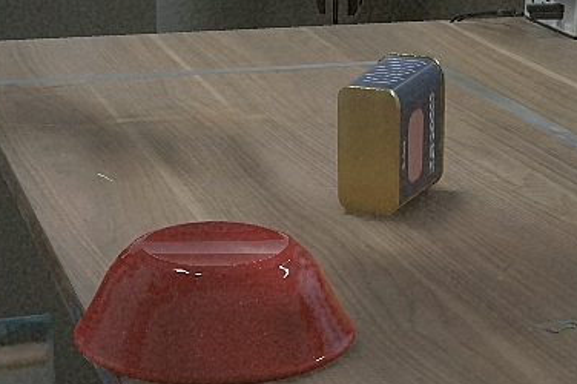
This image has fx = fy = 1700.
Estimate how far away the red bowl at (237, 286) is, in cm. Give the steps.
Actual span ≈ 14.3 cm
Opposite edges: (89, 304), (342, 304)
Span in pixels = 342 - 89 = 253 px
Depth = focal length · actual span / span in pixels = 1700 · 14.3 / 253 = 96.1 cm
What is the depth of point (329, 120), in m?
1.496
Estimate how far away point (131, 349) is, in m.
0.921
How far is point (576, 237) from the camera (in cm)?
116.9
